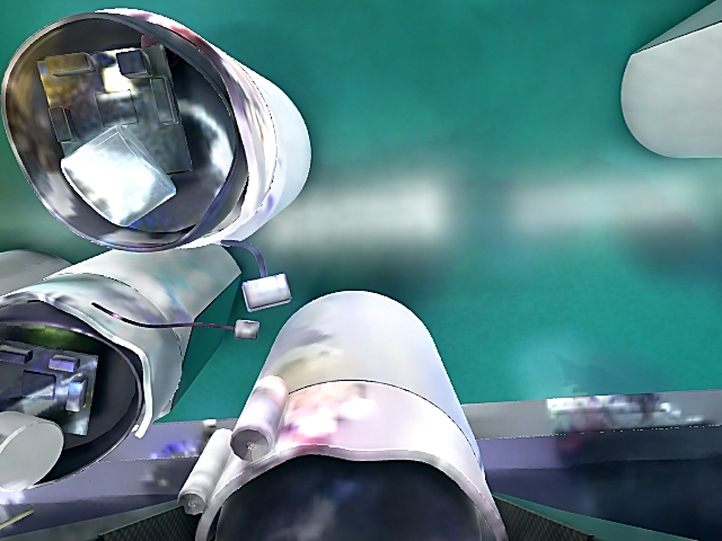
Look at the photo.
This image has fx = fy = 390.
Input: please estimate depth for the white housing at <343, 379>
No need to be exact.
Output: about 12 centimeters
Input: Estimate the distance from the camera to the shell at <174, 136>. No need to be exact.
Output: about 13 centimeters
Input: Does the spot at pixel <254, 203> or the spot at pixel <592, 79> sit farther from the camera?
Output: the spot at pixel <592, 79>
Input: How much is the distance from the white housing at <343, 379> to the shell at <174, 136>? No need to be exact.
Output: about 10 centimeters
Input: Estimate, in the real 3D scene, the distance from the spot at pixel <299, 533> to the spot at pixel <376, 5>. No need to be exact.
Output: about 26 centimeters
